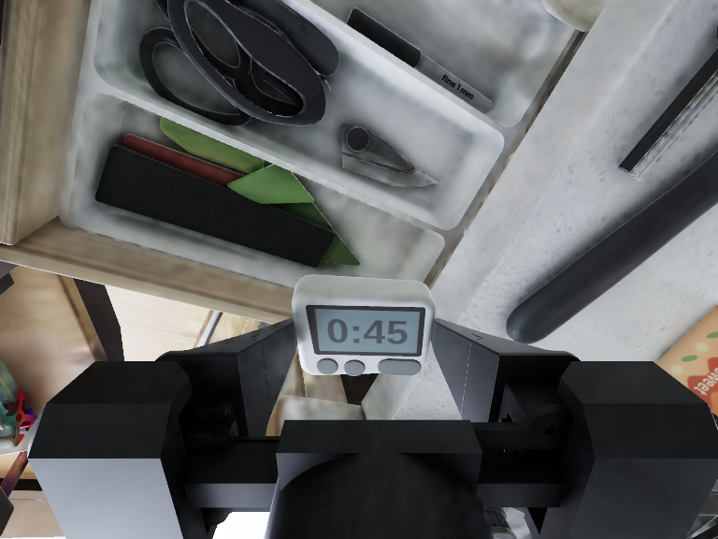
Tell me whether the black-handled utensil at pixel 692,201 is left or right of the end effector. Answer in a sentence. I'd say right.
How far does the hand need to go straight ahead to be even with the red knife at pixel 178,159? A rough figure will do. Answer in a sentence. That'd be 11 cm.
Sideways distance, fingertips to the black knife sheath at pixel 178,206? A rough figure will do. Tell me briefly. 14 cm to the left, more or less.
